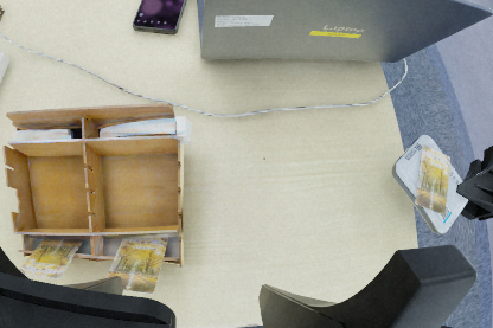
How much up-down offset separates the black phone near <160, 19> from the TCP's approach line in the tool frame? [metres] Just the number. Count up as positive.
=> 0.122
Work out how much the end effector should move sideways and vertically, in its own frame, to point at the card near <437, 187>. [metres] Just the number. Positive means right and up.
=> 0.311, -0.054
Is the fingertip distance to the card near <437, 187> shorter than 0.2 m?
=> no
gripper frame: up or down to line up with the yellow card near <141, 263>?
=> down
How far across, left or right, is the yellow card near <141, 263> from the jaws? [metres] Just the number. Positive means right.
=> -0.063
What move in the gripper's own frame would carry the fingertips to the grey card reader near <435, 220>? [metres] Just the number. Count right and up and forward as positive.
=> 0.303, -0.088, 0.145
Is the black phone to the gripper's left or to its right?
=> left
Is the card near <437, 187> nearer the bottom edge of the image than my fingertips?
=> no
